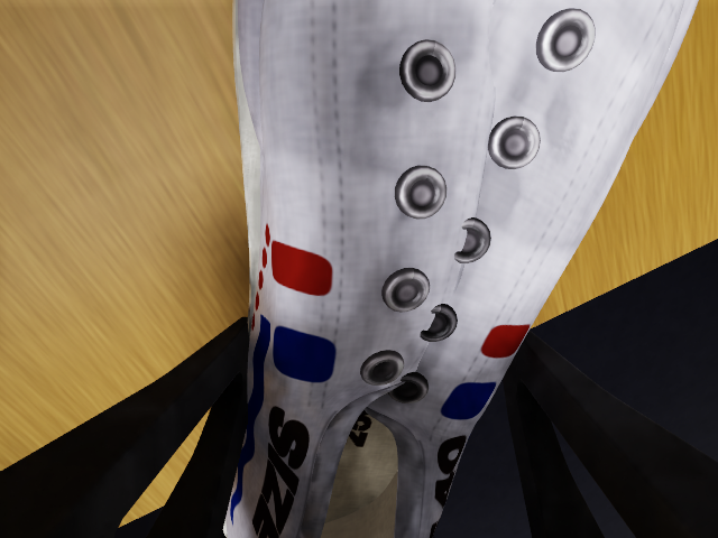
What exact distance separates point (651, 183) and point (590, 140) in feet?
0.432

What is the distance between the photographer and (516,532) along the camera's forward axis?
150.2 cm

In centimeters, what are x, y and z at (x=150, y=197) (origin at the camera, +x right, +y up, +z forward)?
(-7.1, 2.4, 13.9)

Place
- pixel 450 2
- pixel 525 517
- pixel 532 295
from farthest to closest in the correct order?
pixel 525 517
pixel 532 295
pixel 450 2

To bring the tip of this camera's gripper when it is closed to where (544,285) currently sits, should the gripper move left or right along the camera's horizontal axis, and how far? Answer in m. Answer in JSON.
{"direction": "right", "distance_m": 0.033}

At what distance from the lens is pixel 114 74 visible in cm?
12.4

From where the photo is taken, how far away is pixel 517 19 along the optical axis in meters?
0.064

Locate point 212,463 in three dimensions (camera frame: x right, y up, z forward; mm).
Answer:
(-34, -45, 94)

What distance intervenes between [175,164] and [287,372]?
0.299ft

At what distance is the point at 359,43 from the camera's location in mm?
62

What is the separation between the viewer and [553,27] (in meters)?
0.063

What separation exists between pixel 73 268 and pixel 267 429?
0.099m

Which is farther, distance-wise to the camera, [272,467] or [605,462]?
[272,467]

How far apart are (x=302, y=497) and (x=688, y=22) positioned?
120 millimetres

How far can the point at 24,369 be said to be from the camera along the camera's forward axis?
0.153m

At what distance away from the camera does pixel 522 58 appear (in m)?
0.067

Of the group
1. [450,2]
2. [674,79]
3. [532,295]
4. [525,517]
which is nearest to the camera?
[450,2]

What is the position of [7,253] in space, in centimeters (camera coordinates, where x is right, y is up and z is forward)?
(-11.7, 0.5, 13.7)

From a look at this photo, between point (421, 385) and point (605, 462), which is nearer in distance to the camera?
point (605, 462)

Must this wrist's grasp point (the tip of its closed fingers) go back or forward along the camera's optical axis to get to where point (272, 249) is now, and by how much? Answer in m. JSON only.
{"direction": "back", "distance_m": 0.036}

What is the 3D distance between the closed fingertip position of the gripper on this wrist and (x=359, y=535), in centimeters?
9.1

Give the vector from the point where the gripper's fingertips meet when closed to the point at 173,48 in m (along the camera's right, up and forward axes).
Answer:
(-0.062, 0.085, 0.011)

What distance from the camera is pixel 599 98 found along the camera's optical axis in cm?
7.1

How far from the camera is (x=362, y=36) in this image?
0.061 metres

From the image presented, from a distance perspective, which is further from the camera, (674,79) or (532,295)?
(674,79)

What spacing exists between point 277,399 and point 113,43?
0.376ft

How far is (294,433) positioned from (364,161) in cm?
5.7
